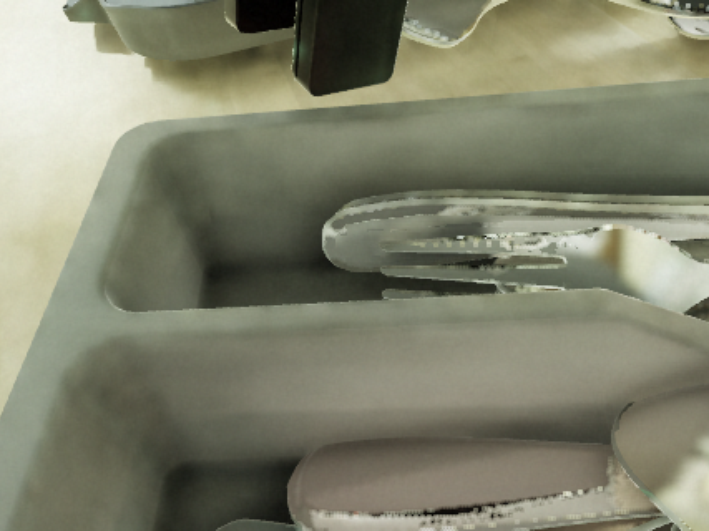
quick q: the fork seen at (646, 267) under 0.21 metres from the cam?
Answer:
yes
quick q: the spot at (288, 422) under 0.05 metres from the cam?
Answer:
no
quick q: the spot at (264, 462) under 0.078 metres from the cam?
Answer:
no
quick q: the spot at (203, 324) under 0.049 metres from the cam?
Answer:
no
quick q: the spot at (248, 24) under 0.071 metres from the cam?
Answer:
no
quick q: the spot at (457, 243) under 0.3 metres from the cam?
Answer:
yes
